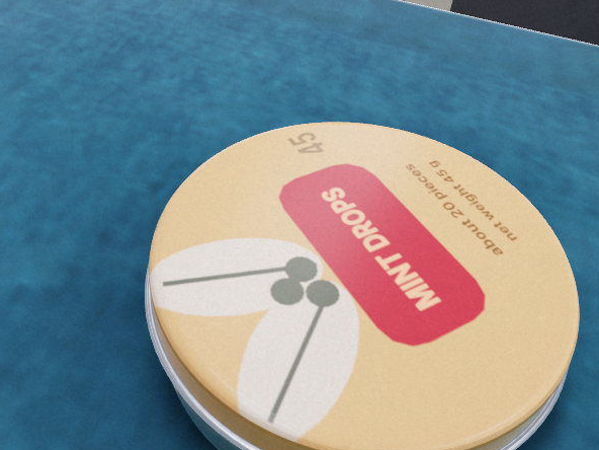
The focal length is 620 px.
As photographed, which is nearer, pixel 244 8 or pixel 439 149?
pixel 439 149

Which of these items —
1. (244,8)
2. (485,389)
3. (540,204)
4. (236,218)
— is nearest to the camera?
(485,389)

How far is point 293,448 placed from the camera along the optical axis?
0.087 meters

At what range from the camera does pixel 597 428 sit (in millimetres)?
118

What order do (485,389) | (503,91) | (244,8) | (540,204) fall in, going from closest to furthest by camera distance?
1. (485,389)
2. (540,204)
3. (503,91)
4. (244,8)

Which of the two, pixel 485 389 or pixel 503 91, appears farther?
pixel 503 91

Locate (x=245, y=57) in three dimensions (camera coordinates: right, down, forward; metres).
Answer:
(-0.017, -0.053, 0.196)

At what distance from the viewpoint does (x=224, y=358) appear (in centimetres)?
9.3

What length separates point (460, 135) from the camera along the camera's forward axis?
177mm

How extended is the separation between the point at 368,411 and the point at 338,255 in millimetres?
29

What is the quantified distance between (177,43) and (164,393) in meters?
0.123

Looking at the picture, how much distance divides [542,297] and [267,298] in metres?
0.046

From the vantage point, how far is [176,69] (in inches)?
7.44

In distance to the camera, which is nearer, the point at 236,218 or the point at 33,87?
the point at 236,218

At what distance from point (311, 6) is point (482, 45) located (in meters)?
0.061

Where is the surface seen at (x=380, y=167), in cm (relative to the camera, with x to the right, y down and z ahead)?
(1.6, -1.1, 12.6)

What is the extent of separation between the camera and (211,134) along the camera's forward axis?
16.9 centimetres

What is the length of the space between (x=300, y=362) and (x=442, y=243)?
3.6 cm

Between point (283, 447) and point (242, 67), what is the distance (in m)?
0.132

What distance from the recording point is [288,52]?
0.200 meters

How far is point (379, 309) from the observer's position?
10.2cm

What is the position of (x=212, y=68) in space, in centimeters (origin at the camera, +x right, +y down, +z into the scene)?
(-2.7, -4.8, 19.1)

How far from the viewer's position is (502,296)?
0.346ft
